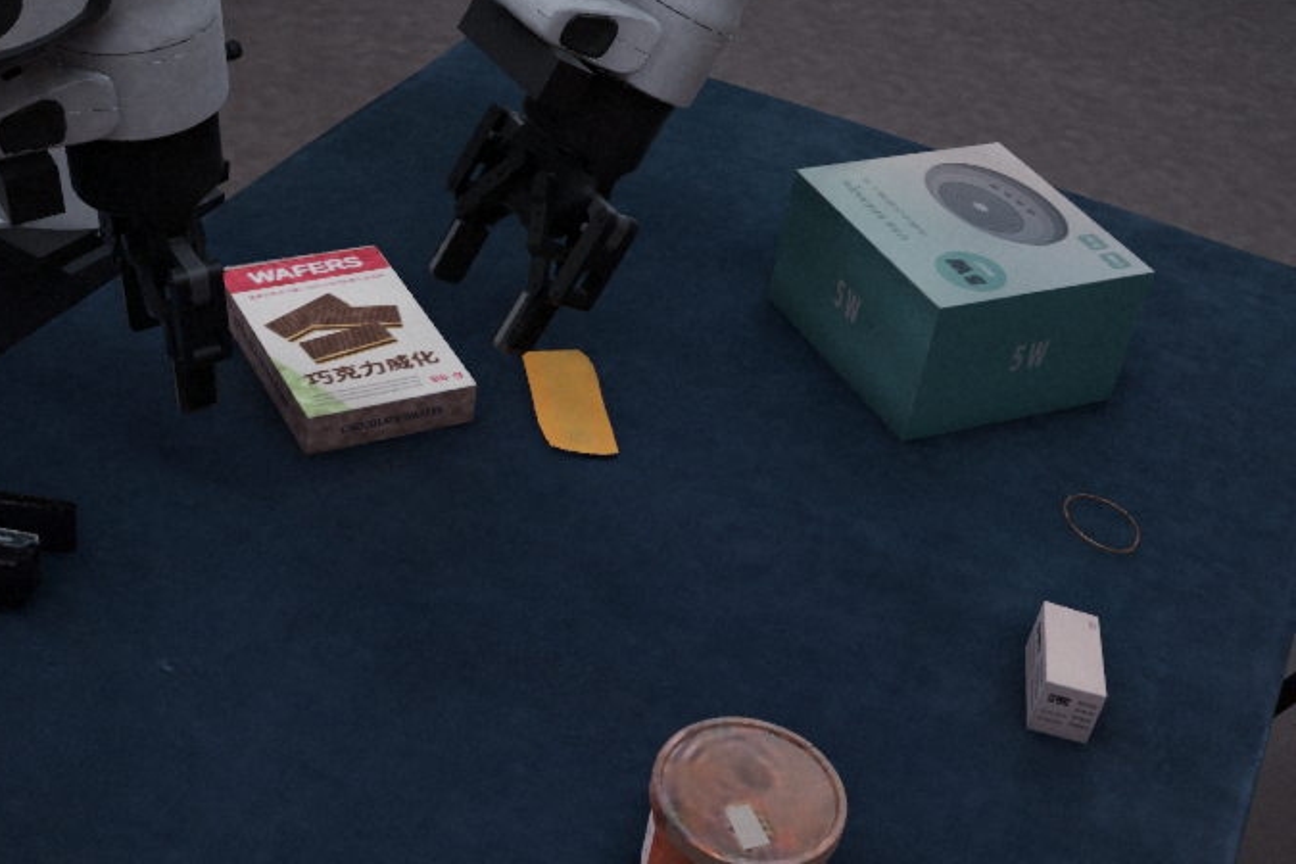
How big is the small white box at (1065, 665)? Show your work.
Real size: about 6.8 cm
Edges: (1065, 606), (1065, 739)
Apparent size = 739 - 606 = 133 px
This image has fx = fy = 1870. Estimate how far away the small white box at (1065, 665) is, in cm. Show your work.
Distance = focal length * real size / apparent size = 1870 * 6.8 / 133 = 95.6 cm
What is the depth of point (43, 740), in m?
0.836
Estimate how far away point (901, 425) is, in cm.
110.0
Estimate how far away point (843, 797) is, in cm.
78.1
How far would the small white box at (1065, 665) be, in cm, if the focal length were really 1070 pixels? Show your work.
Distance = focal length * real size / apparent size = 1070 * 6.8 / 133 = 54.7 cm
